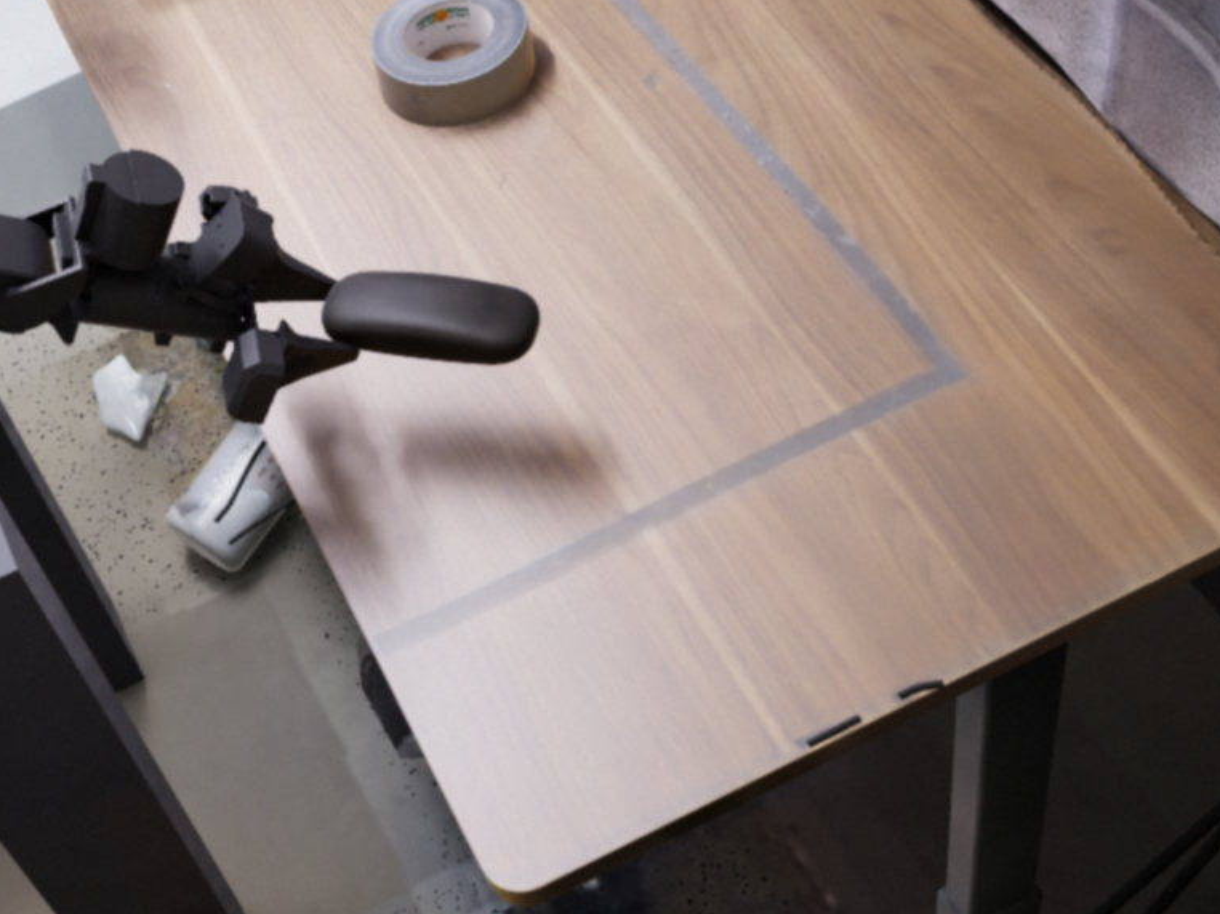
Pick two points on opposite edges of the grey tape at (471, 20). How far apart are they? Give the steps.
Real span ≈ 13.7 cm
Opposite edges: (376, 70), (529, 35)
Span in the image = sqrt((529 - 376)^2 + (70 - 35)^2) = 157 px
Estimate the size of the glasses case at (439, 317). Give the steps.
Real span ≈ 16.4 cm
Opposite edges: (323, 303), (537, 329)
Span in the image = sqrt((537 - 323)^2 + (329 - 303)^2) = 216 px
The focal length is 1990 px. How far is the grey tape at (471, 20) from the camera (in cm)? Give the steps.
Depth = focal length * real span / span in the image = 1990 * 13.7 / 157 = 173.6 cm
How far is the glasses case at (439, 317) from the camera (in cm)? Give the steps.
Depth = focal length * real span / span in the image = 1990 * 16.4 / 216 = 151.1 cm
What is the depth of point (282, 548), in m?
2.621
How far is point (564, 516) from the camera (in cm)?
148.0
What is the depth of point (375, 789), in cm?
238.0
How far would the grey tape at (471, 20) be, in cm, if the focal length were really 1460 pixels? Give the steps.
Depth = focal length * real span / span in the image = 1460 * 13.7 / 157 = 127.4 cm
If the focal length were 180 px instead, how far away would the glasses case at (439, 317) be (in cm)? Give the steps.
Depth = focal length * real span / span in the image = 180 * 16.4 / 216 = 13.7 cm
